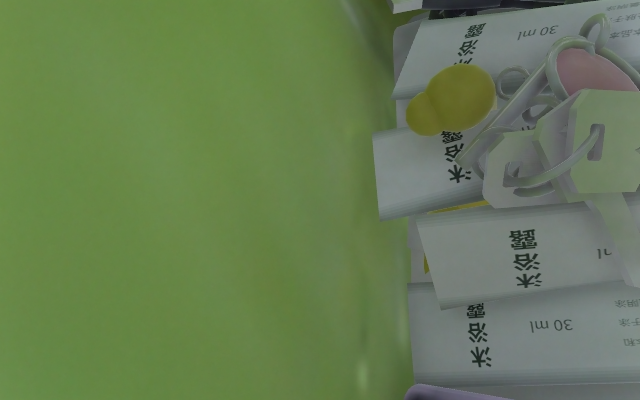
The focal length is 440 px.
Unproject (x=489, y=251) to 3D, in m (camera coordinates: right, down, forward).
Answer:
(0.046, 0.014, 0.119)

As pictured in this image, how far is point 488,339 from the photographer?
0.436 feet

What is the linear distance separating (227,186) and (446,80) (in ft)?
0.23

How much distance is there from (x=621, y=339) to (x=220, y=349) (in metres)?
0.10

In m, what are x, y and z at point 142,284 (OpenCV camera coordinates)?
(-0.028, 0.014, 0.070)

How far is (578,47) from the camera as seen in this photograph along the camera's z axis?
10.7cm

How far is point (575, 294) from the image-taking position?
12.0cm

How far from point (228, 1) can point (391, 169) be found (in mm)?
69

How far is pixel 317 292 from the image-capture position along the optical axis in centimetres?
11.2

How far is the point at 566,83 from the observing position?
4.15 inches

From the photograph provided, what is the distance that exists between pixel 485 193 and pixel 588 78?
0.04 m

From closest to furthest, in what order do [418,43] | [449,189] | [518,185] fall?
[518,185]
[449,189]
[418,43]

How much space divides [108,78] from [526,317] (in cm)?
12.2

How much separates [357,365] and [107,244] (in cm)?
7.9

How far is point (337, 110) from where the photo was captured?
146 mm

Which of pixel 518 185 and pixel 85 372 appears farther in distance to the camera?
pixel 518 185

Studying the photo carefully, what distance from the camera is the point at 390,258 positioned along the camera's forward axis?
15.5cm

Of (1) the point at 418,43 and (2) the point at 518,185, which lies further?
(1) the point at 418,43

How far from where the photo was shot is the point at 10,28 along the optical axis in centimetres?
6.1

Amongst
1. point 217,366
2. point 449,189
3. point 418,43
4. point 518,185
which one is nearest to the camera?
point 217,366

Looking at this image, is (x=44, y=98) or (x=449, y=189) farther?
(x=449, y=189)

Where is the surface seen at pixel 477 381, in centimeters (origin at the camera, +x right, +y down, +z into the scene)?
(4.9, 5.6, 13.5)

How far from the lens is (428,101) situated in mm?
127
